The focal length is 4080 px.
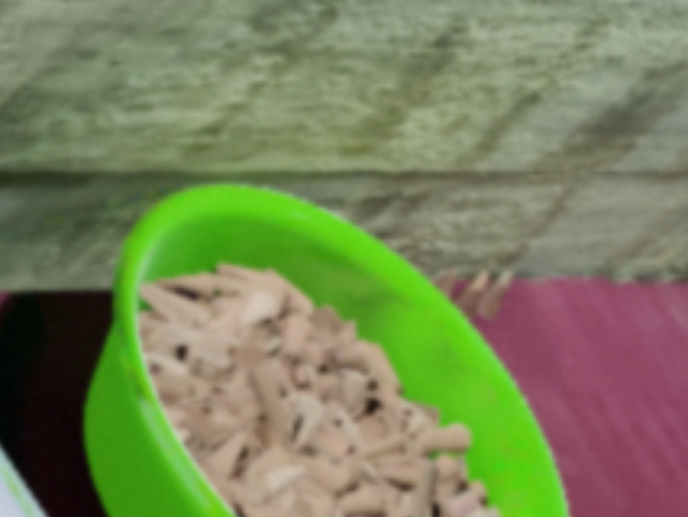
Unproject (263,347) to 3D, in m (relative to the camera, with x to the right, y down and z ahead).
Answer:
(-0.043, 0.047, 2.170)

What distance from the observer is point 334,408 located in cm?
221.3

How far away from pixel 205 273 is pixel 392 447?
139 millimetres

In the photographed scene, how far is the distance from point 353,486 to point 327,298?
13.6cm

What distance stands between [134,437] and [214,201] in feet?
0.561

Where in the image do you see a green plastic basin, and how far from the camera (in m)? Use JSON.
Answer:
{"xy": [508, 437], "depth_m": 2.250}

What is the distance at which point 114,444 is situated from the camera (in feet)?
6.864

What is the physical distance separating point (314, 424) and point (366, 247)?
133 millimetres

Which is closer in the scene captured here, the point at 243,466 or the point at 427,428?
the point at 243,466

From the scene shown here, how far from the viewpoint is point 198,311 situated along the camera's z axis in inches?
84.78

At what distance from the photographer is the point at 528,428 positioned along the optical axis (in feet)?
7.370

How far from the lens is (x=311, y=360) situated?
2.212 meters

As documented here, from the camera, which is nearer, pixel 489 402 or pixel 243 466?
pixel 243 466

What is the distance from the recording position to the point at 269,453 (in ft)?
6.984

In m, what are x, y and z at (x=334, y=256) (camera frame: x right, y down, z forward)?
(-0.005, -0.001, 2.253)

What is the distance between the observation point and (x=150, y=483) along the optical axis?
206.7 cm

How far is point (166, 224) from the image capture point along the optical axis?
214.4cm
